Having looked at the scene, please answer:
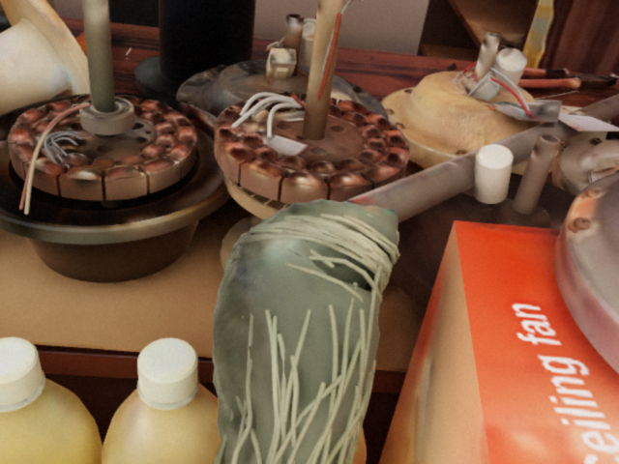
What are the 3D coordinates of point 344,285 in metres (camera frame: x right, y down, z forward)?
(0.015, 0.023, 0.270)

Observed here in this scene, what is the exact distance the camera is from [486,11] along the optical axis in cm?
187.8

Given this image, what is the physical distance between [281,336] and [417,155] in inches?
13.13

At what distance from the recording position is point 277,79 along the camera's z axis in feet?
1.763

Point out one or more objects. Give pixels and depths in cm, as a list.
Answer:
- wound stator [113,156]: 40.4 cm
- green headed pole [292,290]: 27.2 cm

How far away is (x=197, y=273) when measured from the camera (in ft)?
1.464

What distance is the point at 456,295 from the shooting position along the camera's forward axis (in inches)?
11.26

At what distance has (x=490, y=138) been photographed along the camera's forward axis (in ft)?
1.806

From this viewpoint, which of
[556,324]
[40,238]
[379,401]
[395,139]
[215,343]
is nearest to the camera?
[556,324]

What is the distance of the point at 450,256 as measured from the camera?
313mm

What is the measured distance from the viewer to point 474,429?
0.227 metres

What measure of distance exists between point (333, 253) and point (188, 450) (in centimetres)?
13.6

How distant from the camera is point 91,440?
13.67 inches

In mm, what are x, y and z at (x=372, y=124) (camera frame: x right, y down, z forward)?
(44, -75, 433)

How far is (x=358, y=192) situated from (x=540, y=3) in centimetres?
112.3

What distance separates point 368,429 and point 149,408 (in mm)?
195

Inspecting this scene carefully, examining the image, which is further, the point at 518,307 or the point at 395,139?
the point at 395,139

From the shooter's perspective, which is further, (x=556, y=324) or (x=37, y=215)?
(x=37, y=215)
